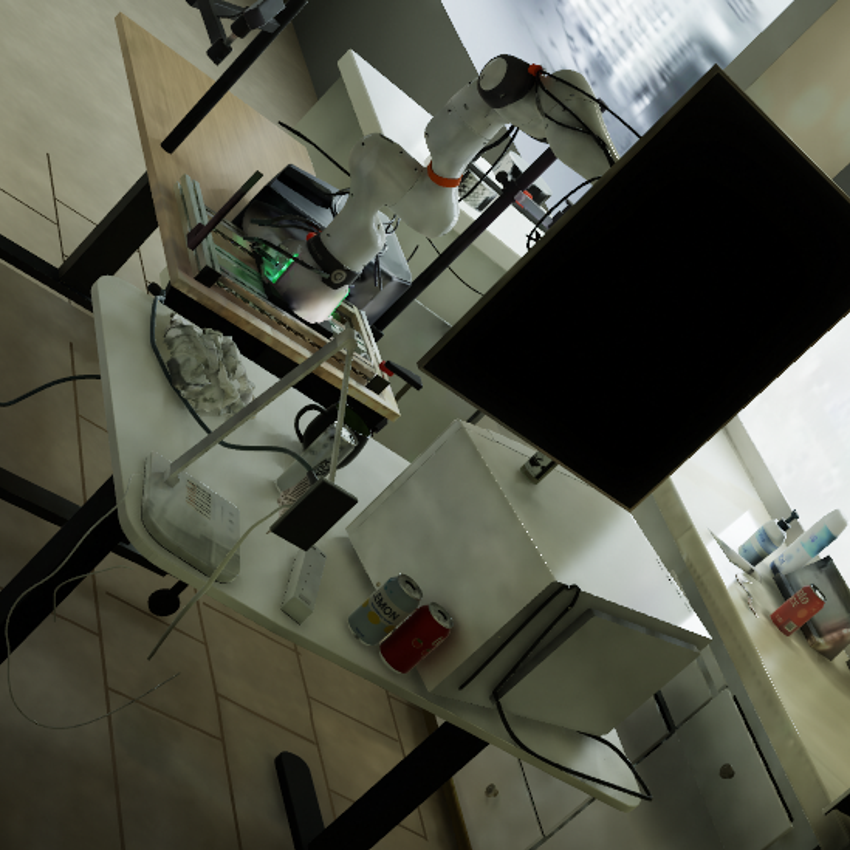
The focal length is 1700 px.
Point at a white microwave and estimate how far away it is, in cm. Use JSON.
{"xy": [595, 666], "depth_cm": 295.0}
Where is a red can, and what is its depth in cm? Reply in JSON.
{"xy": [425, 624], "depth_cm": 275.1}
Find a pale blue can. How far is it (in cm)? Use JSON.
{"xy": [377, 626], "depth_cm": 275.6}
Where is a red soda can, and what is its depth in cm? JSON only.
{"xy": [793, 616], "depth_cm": 389.8}
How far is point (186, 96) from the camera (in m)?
4.026
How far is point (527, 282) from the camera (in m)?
2.316
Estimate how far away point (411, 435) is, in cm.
488.6
